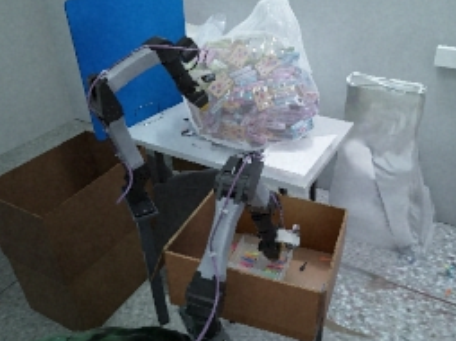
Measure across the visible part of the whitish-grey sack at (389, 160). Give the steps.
Real size ≈ 86.1 cm
Edge pixels: (376, 245), (402, 80)
Size in the image = √((402 − 376)² + (245 − 80)²) = 167 px
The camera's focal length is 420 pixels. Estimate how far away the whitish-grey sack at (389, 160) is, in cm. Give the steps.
Distance from the camera = focal length × real size / size in the image = 420 × 86.1 / 167 = 216.5 cm
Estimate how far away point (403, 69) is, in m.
2.08
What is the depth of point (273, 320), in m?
1.18
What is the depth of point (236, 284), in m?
1.16
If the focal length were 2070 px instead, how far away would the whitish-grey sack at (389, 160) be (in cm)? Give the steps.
Distance from the camera = focal length × real size / size in the image = 2070 × 86.1 / 167 = 1067.2 cm
